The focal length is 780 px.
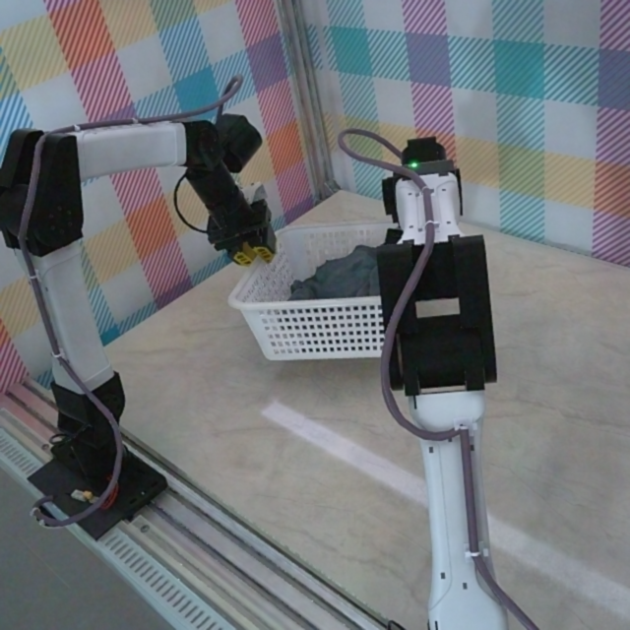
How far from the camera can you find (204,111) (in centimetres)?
101.2

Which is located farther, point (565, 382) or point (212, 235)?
point (212, 235)

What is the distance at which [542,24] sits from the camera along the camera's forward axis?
1.144m

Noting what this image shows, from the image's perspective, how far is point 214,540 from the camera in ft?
3.130

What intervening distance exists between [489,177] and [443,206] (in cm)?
68.0

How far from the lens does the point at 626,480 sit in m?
0.913

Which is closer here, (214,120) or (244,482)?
(244,482)

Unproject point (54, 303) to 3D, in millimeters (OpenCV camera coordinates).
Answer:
(-308, -13, 919)

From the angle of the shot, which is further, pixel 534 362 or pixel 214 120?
pixel 214 120

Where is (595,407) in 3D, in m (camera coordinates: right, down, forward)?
(0.366, 0.120, 1.015)

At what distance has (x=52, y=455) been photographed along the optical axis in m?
1.116

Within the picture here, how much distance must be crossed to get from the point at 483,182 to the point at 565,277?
243mm

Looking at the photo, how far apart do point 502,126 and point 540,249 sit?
0.218 m

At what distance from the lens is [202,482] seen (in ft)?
3.394

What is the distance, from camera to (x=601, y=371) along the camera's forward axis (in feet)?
3.494

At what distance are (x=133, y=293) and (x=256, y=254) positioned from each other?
307mm

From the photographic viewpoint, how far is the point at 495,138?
4.313 feet
